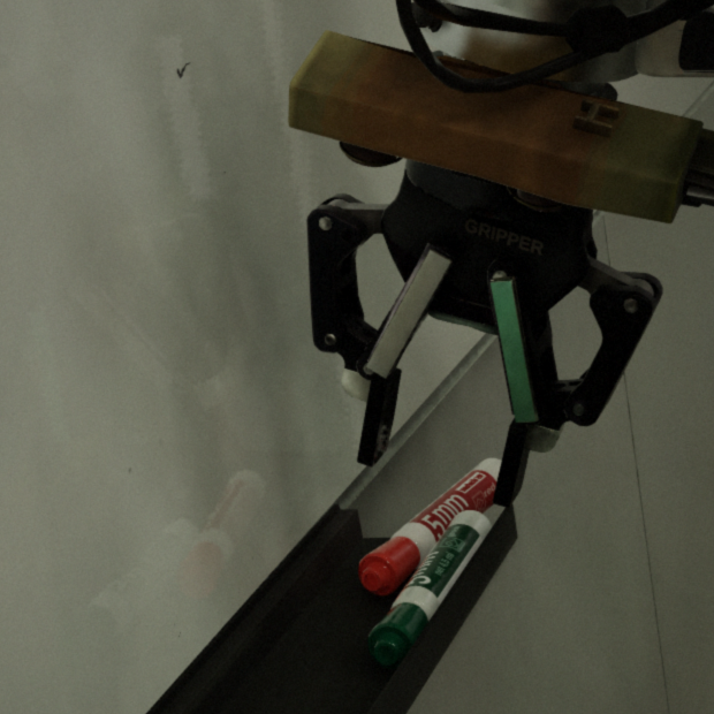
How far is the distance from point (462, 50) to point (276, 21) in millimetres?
138

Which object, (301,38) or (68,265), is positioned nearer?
(68,265)

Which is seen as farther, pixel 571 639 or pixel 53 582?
pixel 571 639

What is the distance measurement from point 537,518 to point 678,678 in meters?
0.413

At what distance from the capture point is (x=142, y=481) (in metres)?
0.699

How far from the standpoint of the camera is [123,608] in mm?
682

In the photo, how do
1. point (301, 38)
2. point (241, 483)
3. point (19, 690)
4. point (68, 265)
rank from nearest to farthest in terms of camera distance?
1. point (19, 690)
2. point (68, 265)
3. point (241, 483)
4. point (301, 38)

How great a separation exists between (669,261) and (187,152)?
36.94 inches

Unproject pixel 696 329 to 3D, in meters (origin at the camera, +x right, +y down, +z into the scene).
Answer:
(0.287, -0.023, 1.721)

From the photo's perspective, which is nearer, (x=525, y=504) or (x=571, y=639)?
(x=525, y=504)

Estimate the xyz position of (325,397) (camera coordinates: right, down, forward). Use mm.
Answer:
(-14, 18, 876)

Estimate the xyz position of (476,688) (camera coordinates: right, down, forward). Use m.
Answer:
(0.062, 0.173, 1.062)

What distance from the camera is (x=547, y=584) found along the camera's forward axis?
1212mm

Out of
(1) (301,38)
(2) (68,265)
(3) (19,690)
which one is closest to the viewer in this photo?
(3) (19,690)

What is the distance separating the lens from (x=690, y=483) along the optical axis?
165.2 cm

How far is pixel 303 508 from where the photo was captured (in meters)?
0.847

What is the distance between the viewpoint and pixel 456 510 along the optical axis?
0.856 m

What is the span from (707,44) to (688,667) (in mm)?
920

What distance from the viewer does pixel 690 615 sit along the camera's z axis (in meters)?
1.616

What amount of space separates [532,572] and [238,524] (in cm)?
43.2

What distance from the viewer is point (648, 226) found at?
5.129ft

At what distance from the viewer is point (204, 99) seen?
76.5 cm

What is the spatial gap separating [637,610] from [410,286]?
0.711m
